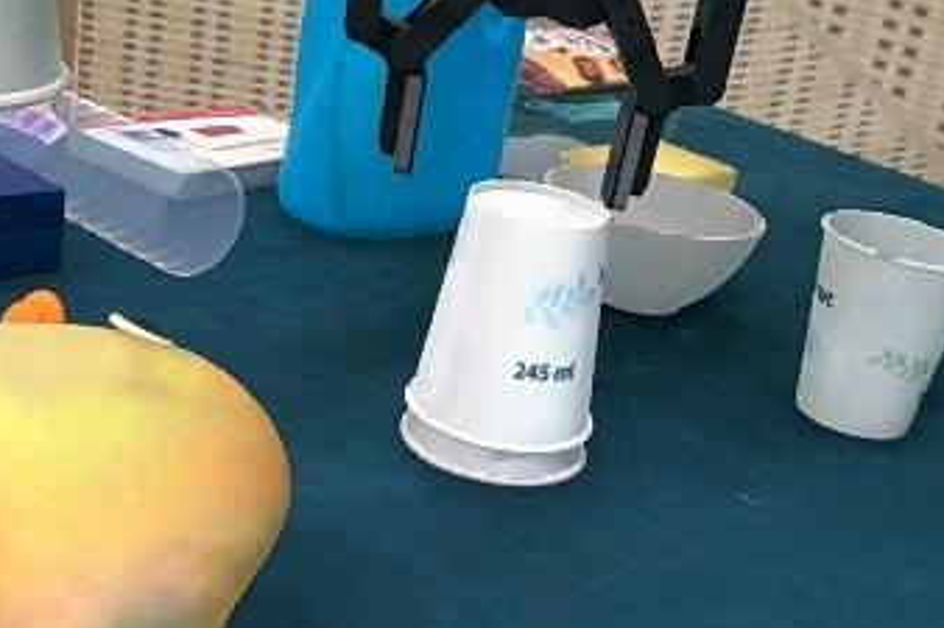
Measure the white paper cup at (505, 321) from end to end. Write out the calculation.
Real size ≈ 10.7 cm
Edge pixels: (494, 451), (519, 181)
Size in pixels = √((519 - 494)² + (451 - 181)²) = 271 px
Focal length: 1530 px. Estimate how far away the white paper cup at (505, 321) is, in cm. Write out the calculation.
Distance from the camera = focal length · real size / size in pixels = 1530 · 10.7 / 271 = 60.4 cm
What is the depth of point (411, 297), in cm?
74.0
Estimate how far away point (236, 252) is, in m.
0.750
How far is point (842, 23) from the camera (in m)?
1.325
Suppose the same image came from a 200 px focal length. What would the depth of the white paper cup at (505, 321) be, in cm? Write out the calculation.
Distance from the camera = focal length · real size / size in pixels = 200 · 10.7 / 271 = 7.9 cm
